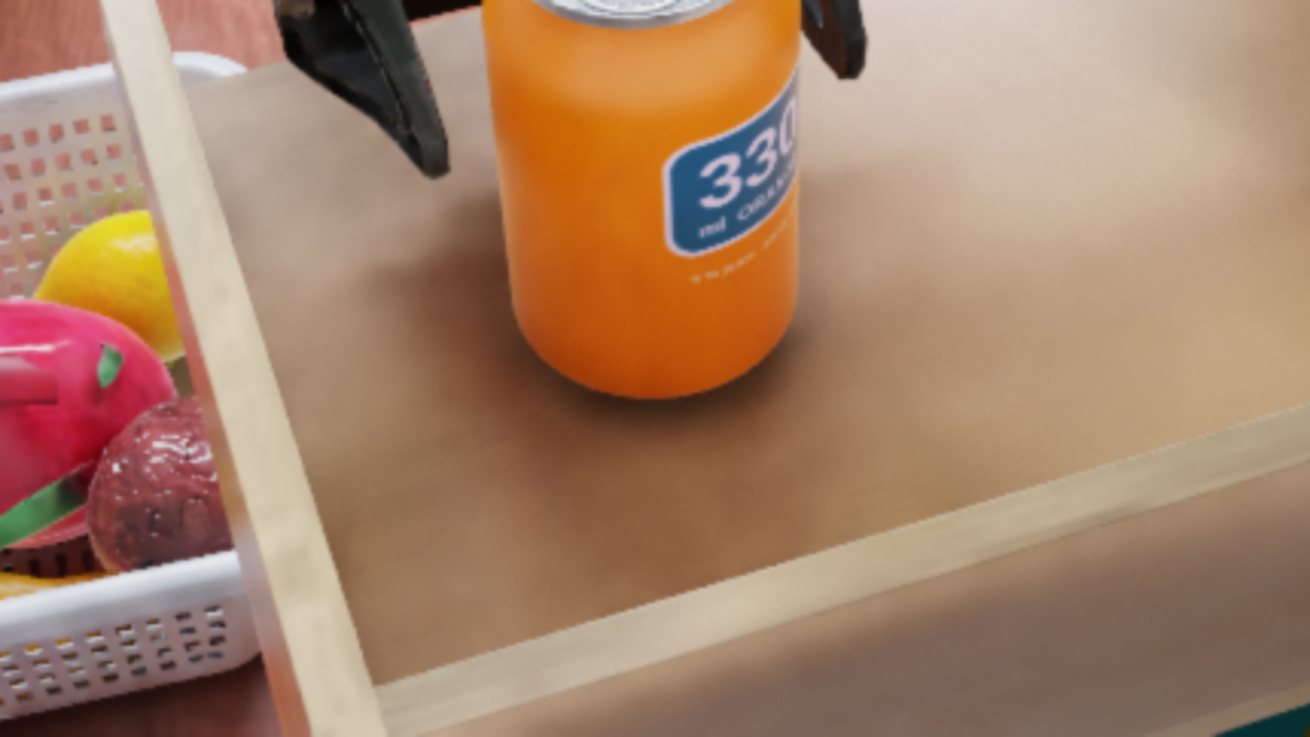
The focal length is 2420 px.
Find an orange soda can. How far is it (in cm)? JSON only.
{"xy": [702, 59], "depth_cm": 47.6}
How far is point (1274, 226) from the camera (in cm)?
57.3
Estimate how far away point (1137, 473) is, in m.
0.428
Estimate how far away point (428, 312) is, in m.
0.574
